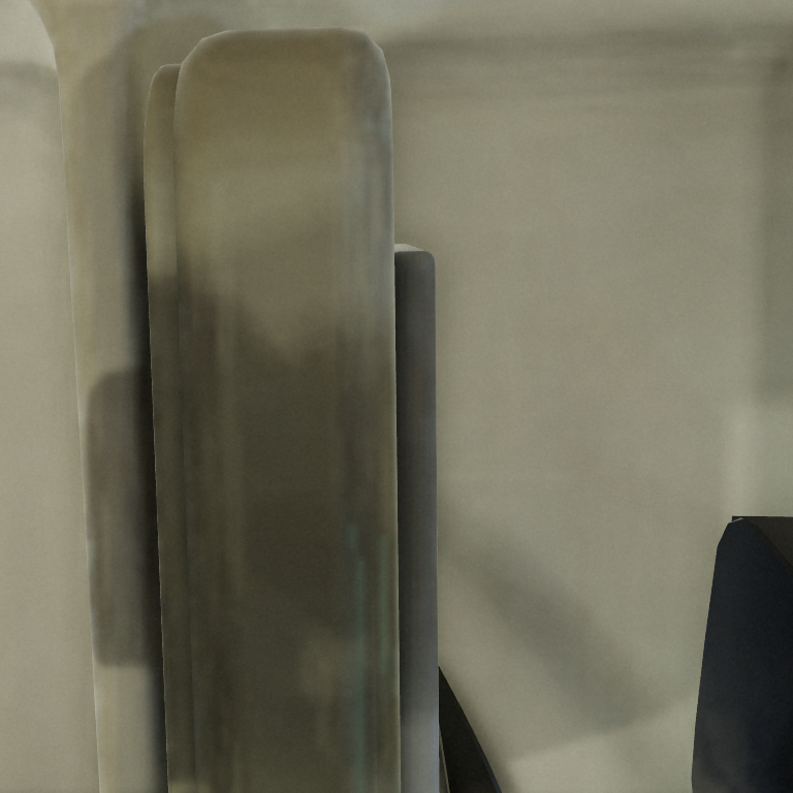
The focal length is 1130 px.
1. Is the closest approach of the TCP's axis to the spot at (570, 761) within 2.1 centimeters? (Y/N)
N
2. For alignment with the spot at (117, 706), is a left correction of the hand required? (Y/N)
Y
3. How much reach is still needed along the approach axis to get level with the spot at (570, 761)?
50 millimeters
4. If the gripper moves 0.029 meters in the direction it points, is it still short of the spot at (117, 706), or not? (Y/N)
N
